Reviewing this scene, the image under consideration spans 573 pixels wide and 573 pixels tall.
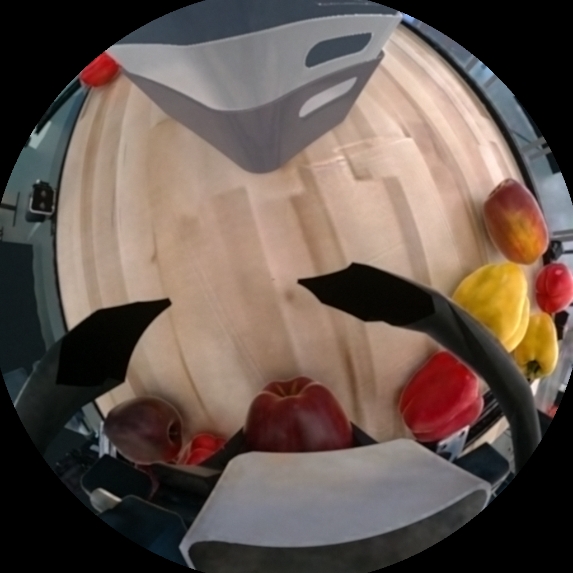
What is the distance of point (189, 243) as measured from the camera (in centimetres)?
14.8

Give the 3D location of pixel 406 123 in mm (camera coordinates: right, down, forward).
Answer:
(127, -173, 142)

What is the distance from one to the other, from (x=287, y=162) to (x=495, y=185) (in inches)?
10.85

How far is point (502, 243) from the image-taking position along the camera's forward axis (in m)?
0.120

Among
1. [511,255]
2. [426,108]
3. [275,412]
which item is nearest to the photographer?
[275,412]

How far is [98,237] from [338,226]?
23.8 cm

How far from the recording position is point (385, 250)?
5.82 inches

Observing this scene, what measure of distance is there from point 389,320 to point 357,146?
0.188 metres

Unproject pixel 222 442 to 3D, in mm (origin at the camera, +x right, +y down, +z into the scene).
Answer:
(-59, 144, 145)

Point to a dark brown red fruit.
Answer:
(135, 431)

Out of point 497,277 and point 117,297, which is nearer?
point 497,277

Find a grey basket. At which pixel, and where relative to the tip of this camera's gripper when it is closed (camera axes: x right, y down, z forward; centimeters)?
(268, 128), offset (-1.8, -18.1, -3.7)

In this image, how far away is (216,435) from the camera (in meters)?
0.155

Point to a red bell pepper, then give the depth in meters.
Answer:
(443, 389), 0.110 meters

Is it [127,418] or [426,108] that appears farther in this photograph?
[426,108]

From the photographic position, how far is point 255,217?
14.7 cm

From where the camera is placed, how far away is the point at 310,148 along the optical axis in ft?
0.474

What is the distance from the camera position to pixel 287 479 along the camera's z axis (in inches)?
0.81

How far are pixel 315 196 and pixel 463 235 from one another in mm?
155

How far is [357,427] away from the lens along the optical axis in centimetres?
10.6

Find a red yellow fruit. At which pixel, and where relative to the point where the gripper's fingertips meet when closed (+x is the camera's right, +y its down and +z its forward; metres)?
[505, 208], offset (0.189, -0.171, -0.021)
